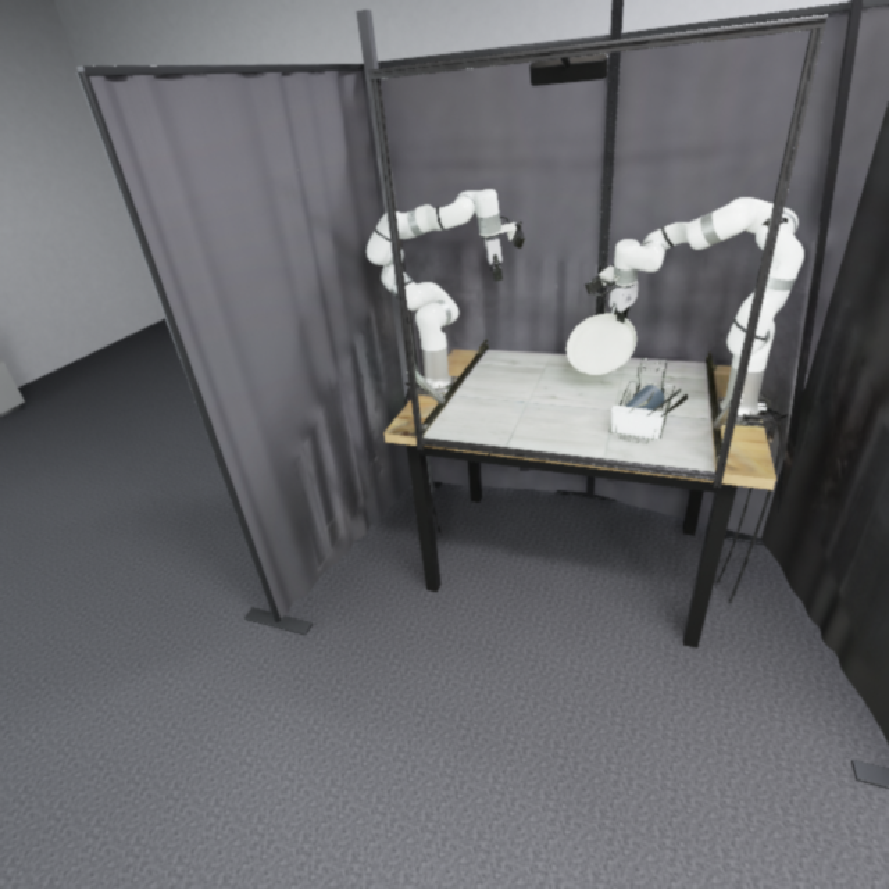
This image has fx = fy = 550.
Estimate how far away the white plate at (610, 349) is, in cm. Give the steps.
True size ≈ 24.9 cm
Opposite edges: (566, 344), (635, 344)
Size in the image = 635 - 566 = 69 px
Distance from the camera = focal length · true size / size in the image = 550 · 24.9 / 69 = 198.5 cm
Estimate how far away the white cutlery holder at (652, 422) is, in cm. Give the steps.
True size ≈ 15.4 cm
Opposite edges: (611, 419), (662, 426)
Size in the image = √((662 - 611)² + (426 - 419)²) = 51 px
Distance from the camera = focal length · true size / size in the image = 550 · 15.4 / 51 = 166.1 cm
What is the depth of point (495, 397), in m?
2.10
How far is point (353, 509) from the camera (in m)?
2.60
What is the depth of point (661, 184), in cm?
197.6
